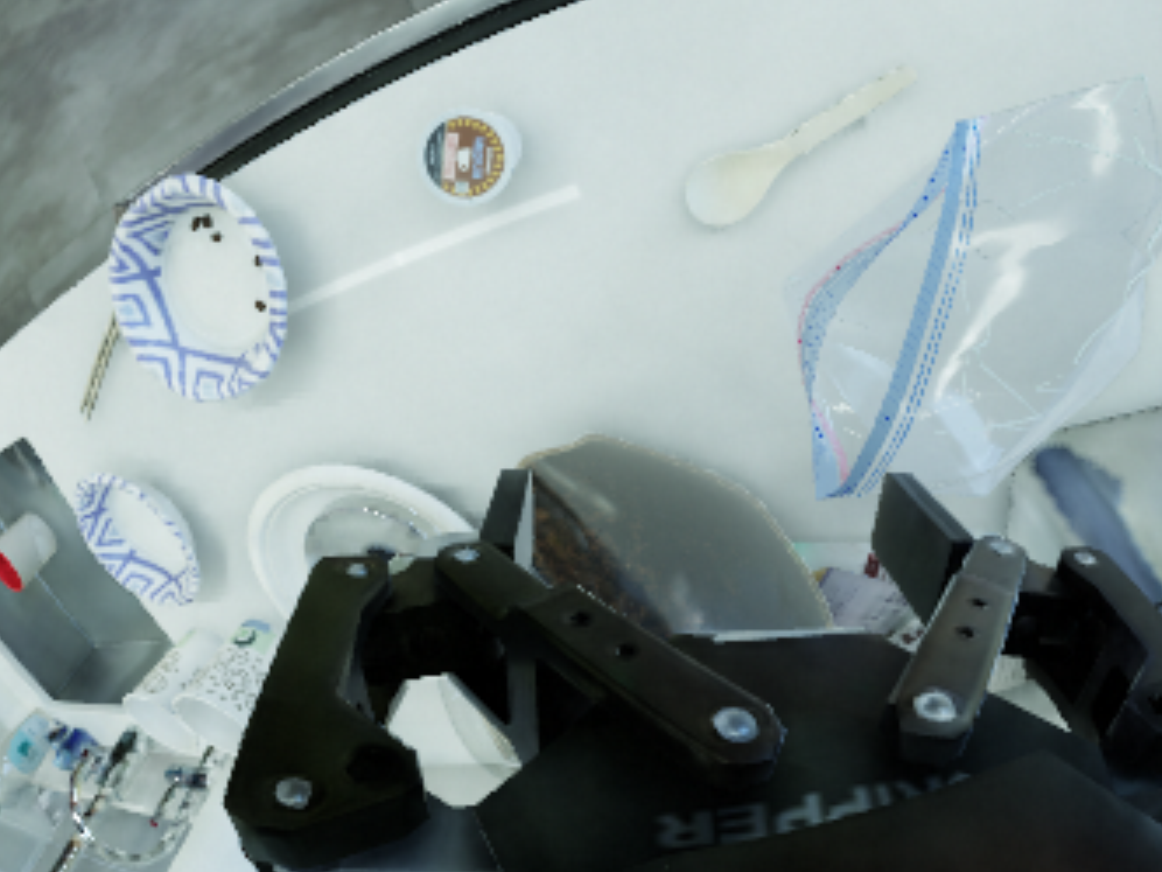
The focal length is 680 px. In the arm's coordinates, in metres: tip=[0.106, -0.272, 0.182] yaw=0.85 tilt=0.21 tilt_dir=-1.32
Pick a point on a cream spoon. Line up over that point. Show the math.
Cream spoon: pixel (719, 187)
Where the gripper would land: (691, 251)
Error right in the image ≈ 0.013 m
Error up in the image ≈ 0.038 m
Image right, in the arm's axes = (cos(yaw), sin(yaw)) = (cos(0.85), sin(0.85)) = (0.660, 0.751)
Image up, in the arm's axes = (-sin(yaw), cos(yaw)) = (-0.751, 0.660)
Move = error right * image right + error up * image up = 0.013 * (0.660, 0.751) + 0.038 * (-0.751, 0.660) = (-0.020, 0.035) m
New position = tip + move = (0.106, -0.272) + (-0.020, 0.035) = (0.086, -0.237) m
Length of the move = sqrt((-0.020)^2 + 0.035^2) = 0.040 m
Already lined up (within 0.02 m)? 0.040 >= 0.02, so no
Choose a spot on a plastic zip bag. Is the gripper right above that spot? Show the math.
Plastic zip bag: pixel (988, 323)
Where the gripper would land: (691, 251)
Error right in the image ≈ 0.139 m
Error up in the image ≈ 0.006 m (measured in the arm's xy plane; from this camera angle, the point appears below the landing spot)
Image right, in the arm's axes = (cos(yaw), sin(yaw)) = (cos(0.85), sin(0.85)) = (0.660, 0.751)
Image up, in the arm's axes = (-sin(yaw), cos(yaw)) = (-0.751, 0.660)
Move = error right * image right + error up * image up = 0.139 * (0.660, 0.751) + 0.006 * (-0.751, 0.660) = (0.087, 0.108) m
New position = tip + move = (0.106, -0.272) + (0.087, 0.108) = (0.193, -0.164) m
Length of the move = sqrt(0.087^2 + 0.108^2) = 0.139 m
Lined up (within 0.02 m)? 0.139 >= 0.02, so no
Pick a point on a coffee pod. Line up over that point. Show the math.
Coffee pod: pixel (470, 148)
Where the gripper would land: (691, 251)
Error right in the image ≈ -0.111 m
Error up in the image ≈ 0.060 m
Image right, in the arm's axes = (cos(yaw), sin(yaw)) = (cos(0.85), sin(0.85)) = (0.660, 0.751)
Image up, in the arm's axes = (-sin(yaw), cos(yaw)) = (-0.751, 0.660)
Move = error right * image right + error up * image up = -0.111 * (0.660, 0.751) + 0.060 * (-0.751, 0.660) = (-0.118, -0.044) m
New position = tip + move = (0.106, -0.272) + (-0.118, -0.044) = (-0.012, -0.316) m
Length of the move = sqrt((-0.118)^2 + (-0.044)^2) = 0.126 m
Already lined up (within 0.02 m)? 0.126 >= 0.02, so no
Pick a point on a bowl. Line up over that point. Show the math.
Bowl: pixel (162, 285)
Where the gripper would land: (691, 251)
Error right in the image ≈ -0.359 m
Error up in the image ≈ -0.026 m
Image right, in the arm's axes = (cos(yaw), sin(yaw)) = (cos(0.85), sin(0.85)) = (0.660, 0.751)
Image up, in the arm's axes = (-sin(yaw), cos(yaw)) = (-0.751, 0.660)
Move = error right * image right + error up * image up = -0.359 * (0.660, 0.751) + (-0.026) * (-0.751, 0.660) = (-0.217, -0.287) m
New position = tip + move = (0.106, -0.272) + (-0.217, -0.287) = (-0.111, -0.559) m
Length of the move = sqrt((-0.217)^2 + (-0.287)^2) = 0.360 m
Already lined up (within 0.02 m)? 0.360 >= 0.02, so no
